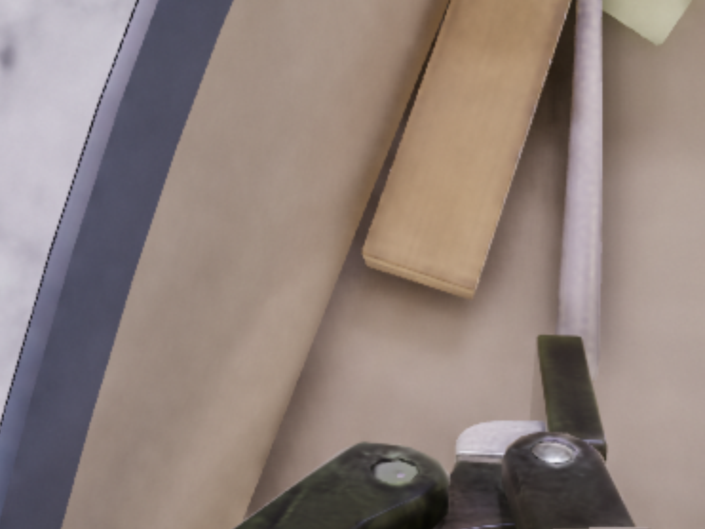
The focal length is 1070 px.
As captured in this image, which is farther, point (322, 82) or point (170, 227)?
point (322, 82)

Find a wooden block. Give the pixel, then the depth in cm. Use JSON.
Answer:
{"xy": [434, 158], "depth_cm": 23.0}

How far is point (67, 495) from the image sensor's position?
5.57 inches

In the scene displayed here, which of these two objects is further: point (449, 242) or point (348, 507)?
point (449, 242)

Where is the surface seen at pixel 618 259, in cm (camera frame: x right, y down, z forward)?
(6.0, -0.1, 23.7)

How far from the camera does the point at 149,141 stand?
14.2 cm

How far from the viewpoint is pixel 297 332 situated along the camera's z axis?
0.225 meters

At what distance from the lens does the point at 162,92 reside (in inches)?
5.60

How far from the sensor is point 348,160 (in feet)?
0.725

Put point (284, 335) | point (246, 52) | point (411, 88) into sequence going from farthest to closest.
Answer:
1. point (411, 88)
2. point (284, 335)
3. point (246, 52)

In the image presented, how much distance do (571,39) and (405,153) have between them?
0.052 metres

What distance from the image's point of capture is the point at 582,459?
0.393 ft

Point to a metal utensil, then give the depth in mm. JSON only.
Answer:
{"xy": [584, 187], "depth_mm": 235}

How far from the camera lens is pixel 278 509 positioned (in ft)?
0.363

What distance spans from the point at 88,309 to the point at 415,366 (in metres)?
0.112

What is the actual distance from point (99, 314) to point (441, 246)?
0.101 metres

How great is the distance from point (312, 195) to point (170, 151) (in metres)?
0.061

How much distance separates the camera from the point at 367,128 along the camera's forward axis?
0.226 metres

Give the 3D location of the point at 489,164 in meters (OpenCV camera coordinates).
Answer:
(0.030, -0.022, 0.229)
